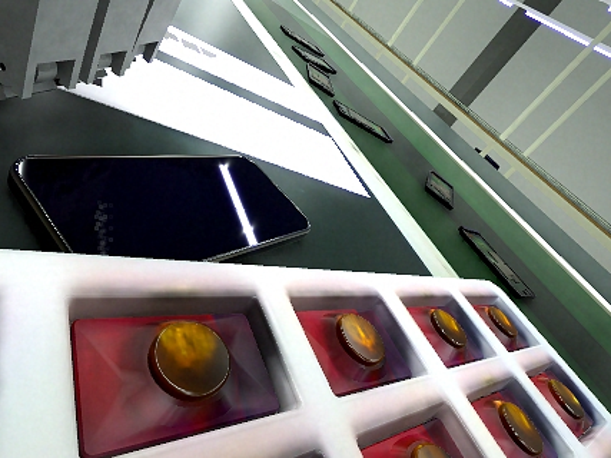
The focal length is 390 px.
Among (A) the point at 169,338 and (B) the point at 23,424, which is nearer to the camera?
(B) the point at 23,424

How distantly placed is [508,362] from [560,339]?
304 mm

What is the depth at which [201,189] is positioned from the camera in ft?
0.72

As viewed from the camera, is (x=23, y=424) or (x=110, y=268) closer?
(x=23, y=424)

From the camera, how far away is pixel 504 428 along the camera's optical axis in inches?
6.26

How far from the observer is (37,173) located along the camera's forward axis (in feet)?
0.53

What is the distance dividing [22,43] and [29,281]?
98 mm

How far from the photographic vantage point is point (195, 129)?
289 millimetres

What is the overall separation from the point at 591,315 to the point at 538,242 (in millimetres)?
215

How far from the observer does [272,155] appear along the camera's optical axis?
1.102ft

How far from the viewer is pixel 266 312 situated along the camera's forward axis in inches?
4.95

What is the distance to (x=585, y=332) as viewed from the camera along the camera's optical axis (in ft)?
1.70

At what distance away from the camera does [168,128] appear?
27.2cm

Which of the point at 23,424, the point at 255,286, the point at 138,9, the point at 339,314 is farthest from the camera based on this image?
the point at 138,9

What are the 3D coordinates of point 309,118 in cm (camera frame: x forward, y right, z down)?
(49.1, 0.5, -14.1)

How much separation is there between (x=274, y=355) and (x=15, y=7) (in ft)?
0.47

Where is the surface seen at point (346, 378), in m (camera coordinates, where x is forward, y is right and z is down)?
(0.133, 0.014, 0.051)
